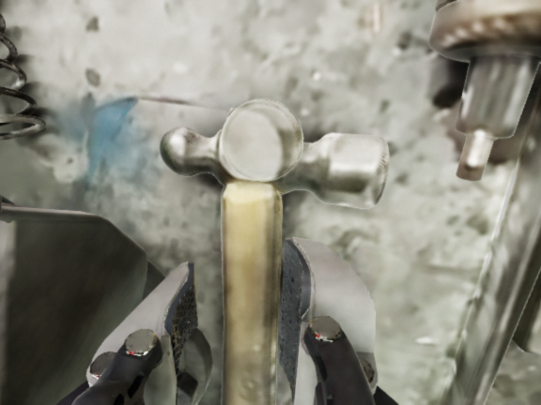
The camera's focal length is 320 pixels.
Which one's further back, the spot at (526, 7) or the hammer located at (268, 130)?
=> hammer located at (268, 130)
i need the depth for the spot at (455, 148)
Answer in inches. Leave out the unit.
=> 5.3
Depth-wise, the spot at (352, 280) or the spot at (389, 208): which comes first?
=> spot at (352, 280)
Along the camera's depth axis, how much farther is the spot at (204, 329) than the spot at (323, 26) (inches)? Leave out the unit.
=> 1.4
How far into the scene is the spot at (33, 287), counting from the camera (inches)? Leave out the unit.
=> 3.1
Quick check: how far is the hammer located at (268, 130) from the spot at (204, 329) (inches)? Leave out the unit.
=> 4.4
